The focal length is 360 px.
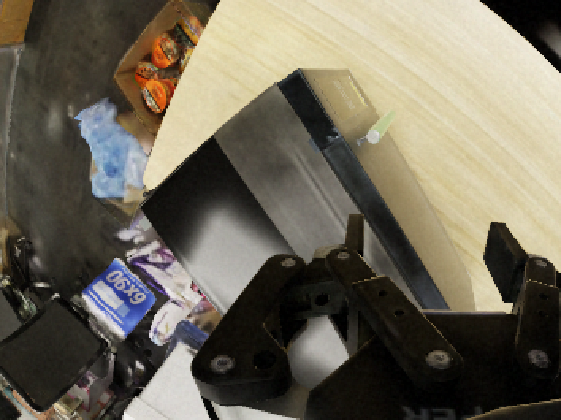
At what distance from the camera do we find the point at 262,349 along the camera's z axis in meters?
0.081

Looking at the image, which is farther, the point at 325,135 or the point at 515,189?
the point at 515,189

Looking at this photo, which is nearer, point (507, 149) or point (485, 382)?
point (485, 382)

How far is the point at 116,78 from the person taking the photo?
1.312 meters

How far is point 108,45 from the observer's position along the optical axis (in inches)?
59.78

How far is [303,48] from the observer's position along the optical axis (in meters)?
0.565

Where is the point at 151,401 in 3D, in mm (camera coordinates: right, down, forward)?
(-314, 413, 691)

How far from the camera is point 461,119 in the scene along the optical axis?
19.95 inches

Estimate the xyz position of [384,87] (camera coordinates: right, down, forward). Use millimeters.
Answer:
(161, -202, 539)

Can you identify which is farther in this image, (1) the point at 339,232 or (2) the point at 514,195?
(2) the point at 514,195

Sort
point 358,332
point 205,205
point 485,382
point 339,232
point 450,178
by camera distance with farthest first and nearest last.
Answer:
1. point 450,178
2. point 205,205
3. point 339,232
4. point 358,332
5. point 485,382

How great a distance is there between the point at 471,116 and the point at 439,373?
54.6 cm

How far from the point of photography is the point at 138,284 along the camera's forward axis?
109.6 centimetres

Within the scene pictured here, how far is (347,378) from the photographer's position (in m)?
0.073

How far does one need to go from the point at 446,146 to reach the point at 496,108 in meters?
0.108

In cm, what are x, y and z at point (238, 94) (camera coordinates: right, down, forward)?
(-8.4, -21.4, 64.0)

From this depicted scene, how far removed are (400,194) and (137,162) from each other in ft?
4.070

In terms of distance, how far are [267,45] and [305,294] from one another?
56.8 cm

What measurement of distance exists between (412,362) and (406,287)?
0.328 metres

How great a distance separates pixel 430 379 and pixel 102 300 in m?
1.134

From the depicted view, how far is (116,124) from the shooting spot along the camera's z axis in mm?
1384

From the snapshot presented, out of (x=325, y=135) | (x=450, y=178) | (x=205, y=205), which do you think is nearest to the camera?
(x=325, y=135)

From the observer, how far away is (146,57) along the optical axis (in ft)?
4.425
